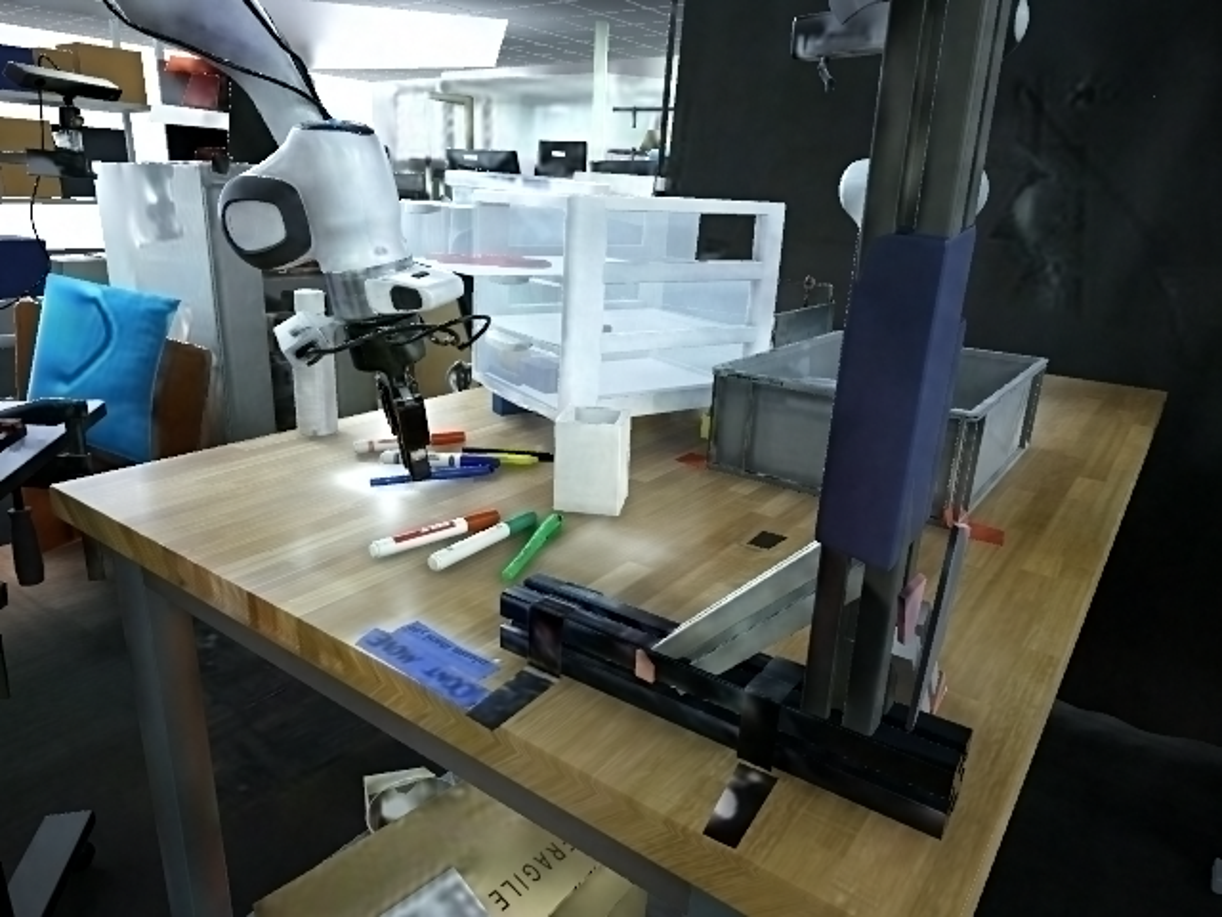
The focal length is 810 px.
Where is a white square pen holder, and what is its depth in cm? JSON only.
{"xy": [602, 476], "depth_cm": 80.4}
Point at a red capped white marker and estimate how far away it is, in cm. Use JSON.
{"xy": [377, 547], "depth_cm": 69.7}
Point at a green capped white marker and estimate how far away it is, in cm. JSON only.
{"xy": [503, 530], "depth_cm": 74.5}
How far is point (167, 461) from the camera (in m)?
0.922
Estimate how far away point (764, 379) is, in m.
0.894
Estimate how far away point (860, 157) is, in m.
1.796
